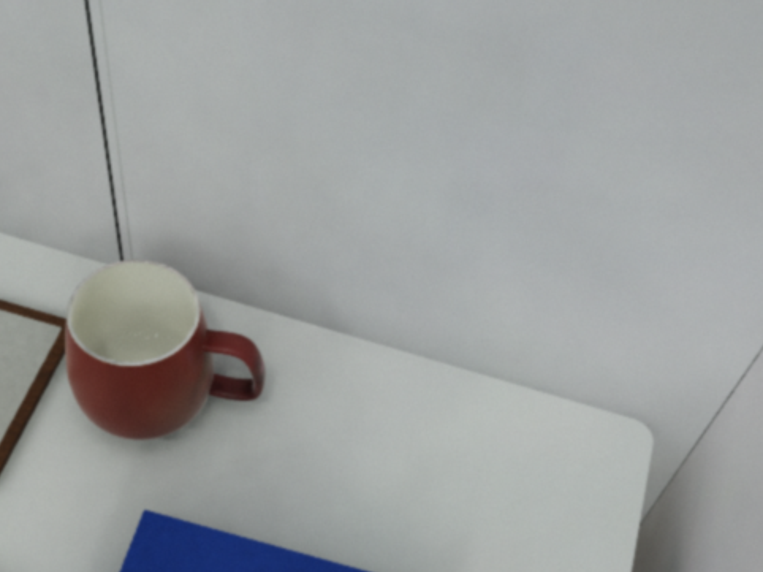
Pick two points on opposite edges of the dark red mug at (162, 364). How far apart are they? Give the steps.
Physical size ≈ 10.9 cm
Endpoints: (120, 261), (187, 424)
Size in pixels = √((187 - 120)² + (424 - 261)²) = 176 px
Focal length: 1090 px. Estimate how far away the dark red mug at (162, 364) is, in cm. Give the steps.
Distance = focal length · physical size / size in pixels = 1090 · 10.9 / 176 = 67.5 cm
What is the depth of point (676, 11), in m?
0.480
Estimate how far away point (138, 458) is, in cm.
69.3
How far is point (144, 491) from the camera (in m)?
0.680
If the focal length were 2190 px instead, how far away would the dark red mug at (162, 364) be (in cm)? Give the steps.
Distance = focal length · physical size / size in pixels = 2190 · 10.9 / 176 = 135.6 cm
